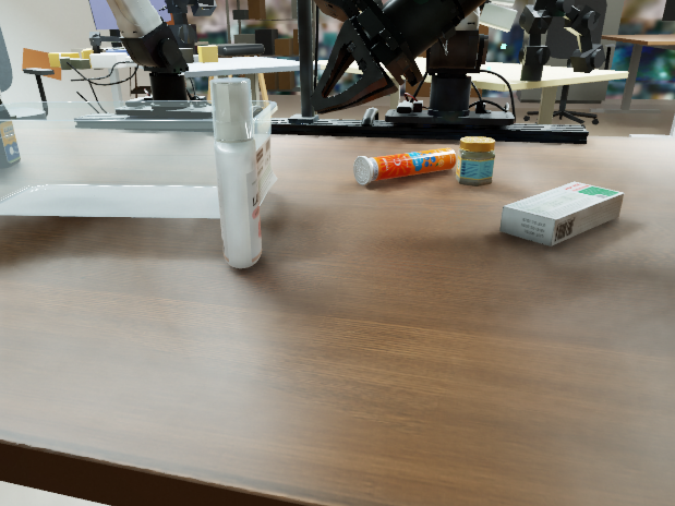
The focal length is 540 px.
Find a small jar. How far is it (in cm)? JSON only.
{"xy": [470, 169], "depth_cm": 62.2}
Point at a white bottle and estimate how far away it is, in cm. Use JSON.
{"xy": [243, 230], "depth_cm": 41.3}
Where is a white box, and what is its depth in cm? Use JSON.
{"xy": [565, 215], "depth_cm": 45.8}
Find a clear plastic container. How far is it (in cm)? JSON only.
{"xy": [47, 141], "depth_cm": 51.3}
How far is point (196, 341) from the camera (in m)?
0.33
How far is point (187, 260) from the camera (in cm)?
44.8
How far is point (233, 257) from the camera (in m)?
0.42
